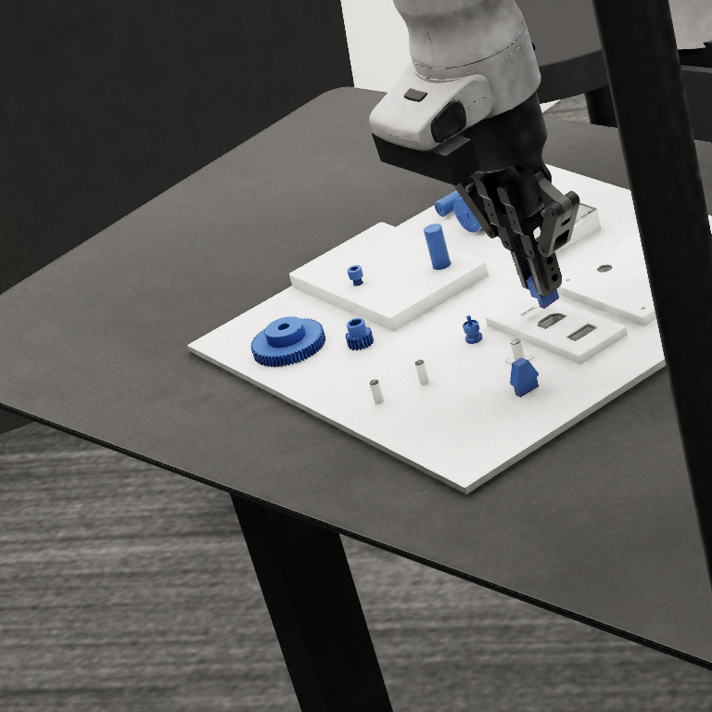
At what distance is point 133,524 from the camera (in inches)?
120.55

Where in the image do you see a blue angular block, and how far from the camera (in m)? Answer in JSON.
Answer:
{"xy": [519, 372], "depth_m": 1.627}

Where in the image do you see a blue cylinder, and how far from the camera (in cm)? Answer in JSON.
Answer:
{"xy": [433, 247], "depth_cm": 180.9}

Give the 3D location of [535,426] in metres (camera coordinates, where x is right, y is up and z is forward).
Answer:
(0.133, -0.053, 1.597)

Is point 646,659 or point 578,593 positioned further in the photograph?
point 646,659

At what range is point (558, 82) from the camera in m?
2.90

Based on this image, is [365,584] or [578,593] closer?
[578,593]

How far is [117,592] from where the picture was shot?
2.92 m

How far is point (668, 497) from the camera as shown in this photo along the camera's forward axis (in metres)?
1.49

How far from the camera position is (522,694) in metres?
2.53

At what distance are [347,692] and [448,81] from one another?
2.957ft

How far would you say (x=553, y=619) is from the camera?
2635mm

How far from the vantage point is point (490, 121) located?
158.2 cm

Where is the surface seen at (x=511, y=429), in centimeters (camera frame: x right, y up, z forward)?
(11.6, -5.5, 160.1)

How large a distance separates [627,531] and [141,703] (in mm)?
1345

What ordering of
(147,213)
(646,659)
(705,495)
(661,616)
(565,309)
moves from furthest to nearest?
(646,659) > (147,213) > (565,309) > (661,616) > (705,495)

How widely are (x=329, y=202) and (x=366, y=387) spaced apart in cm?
37.7

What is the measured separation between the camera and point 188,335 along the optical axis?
187.7cm

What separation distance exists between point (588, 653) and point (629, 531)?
1.12 m
